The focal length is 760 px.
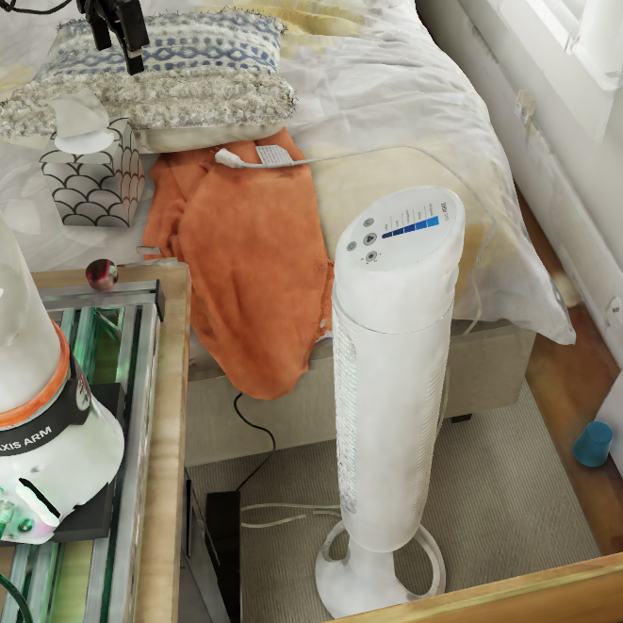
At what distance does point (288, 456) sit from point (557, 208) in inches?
37.27

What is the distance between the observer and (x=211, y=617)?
1.068 meters

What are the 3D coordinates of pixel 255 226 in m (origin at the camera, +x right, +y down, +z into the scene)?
(-0.085, -0.130, 1.163)

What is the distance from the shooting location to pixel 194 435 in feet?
4.732

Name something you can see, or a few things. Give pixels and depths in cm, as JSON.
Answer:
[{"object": "white tissue", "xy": [78, 106], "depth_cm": 116.8}, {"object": "blue cup", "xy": [598, 447], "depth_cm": 158.0}, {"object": "scale patterned tissue box", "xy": [109, 157], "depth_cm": 112.8}, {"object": "white fan", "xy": [404, 226], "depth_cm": 76.0}]

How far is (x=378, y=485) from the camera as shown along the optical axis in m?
1.066

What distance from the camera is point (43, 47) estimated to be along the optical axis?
1.585 metres

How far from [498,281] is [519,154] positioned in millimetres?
998

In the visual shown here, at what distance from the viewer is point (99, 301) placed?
0.948 meters

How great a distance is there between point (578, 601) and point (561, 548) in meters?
0.752

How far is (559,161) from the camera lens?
192.9 cm

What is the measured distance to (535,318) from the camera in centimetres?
130.2

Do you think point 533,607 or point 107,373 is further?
point 107,373

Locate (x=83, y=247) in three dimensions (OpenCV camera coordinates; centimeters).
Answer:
(-36.3, -10.2, 121.0)

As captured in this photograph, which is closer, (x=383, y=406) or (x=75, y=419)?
(x=75, y=419)

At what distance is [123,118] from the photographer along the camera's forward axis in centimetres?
118.7

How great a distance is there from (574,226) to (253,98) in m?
1.004

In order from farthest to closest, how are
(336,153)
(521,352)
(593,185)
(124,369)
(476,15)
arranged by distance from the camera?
(476,15) > (593,185) > (521,352) > (336,153) > (124,369)
